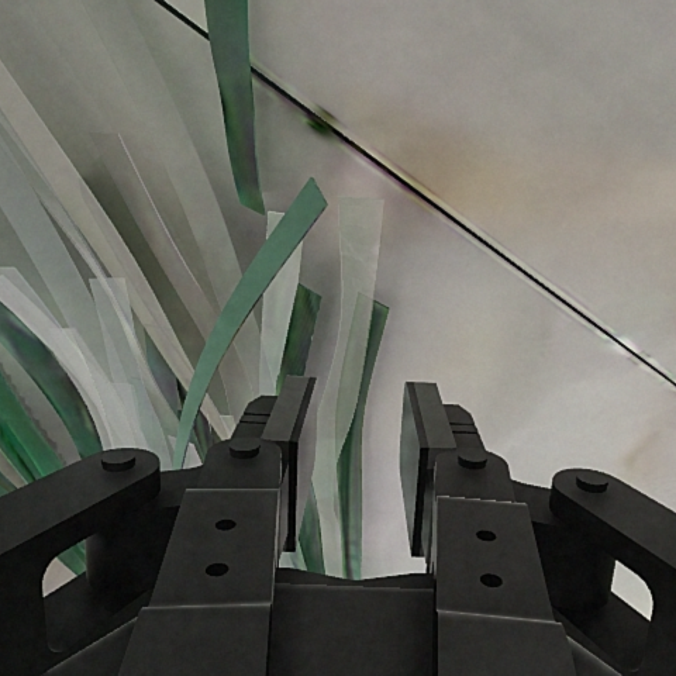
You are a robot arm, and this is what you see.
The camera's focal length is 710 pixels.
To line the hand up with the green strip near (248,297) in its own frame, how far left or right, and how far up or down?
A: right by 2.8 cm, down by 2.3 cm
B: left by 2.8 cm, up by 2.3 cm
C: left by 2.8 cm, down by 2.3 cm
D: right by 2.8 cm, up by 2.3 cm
B
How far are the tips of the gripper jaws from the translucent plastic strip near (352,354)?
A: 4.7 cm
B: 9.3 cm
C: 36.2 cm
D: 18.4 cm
A
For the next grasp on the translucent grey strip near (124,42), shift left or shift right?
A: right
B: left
B
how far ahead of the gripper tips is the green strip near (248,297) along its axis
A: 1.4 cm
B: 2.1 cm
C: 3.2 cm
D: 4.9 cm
C
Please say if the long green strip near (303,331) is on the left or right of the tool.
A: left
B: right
A
